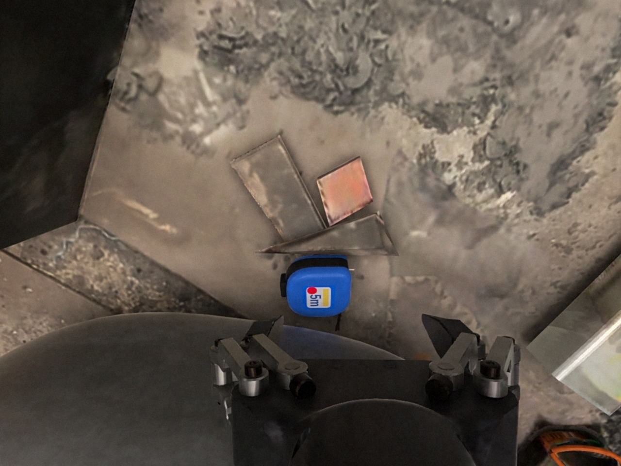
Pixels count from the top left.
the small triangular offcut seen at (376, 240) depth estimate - 33 cm
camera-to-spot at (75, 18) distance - 24 cm
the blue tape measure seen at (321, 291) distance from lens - 32 cm
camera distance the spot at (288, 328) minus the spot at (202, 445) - 12 cm
